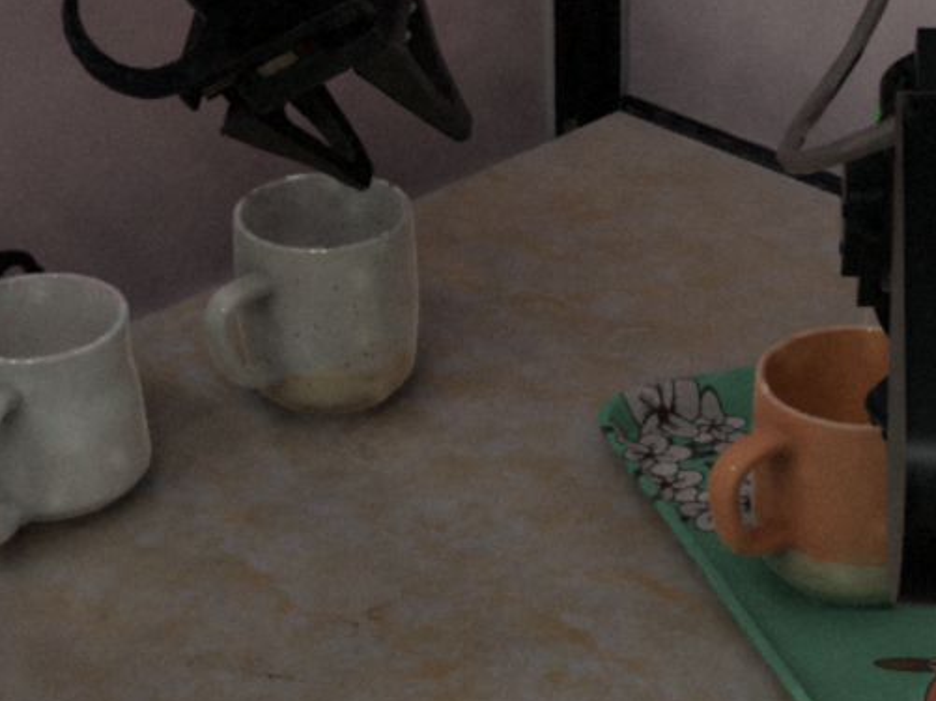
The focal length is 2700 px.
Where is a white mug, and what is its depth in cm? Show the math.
Pixel: (32, 387)
Edges: (20, 274), (59, 519)
Size in the image = sqrt((59 - 20)^2 + (519 - 274)^2) = 248 px
True size ≈ 12.1 cm
Depth = focal length * true size / size in the image = 2700 * 12.1 / 248 = 131.7 cm
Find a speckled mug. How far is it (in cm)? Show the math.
Pixel: (344, 266)
Edges: (311, 172), (311, 414)
Size in the image = 414 - 172 = 242 px
True size ≈ 12.3 cm
Depth = focal length * true size / size in the image = 2700 * 12.3 / 242 = 137.2 cm
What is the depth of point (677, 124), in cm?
165.9
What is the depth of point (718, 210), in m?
1.522
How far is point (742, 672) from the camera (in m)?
1.132
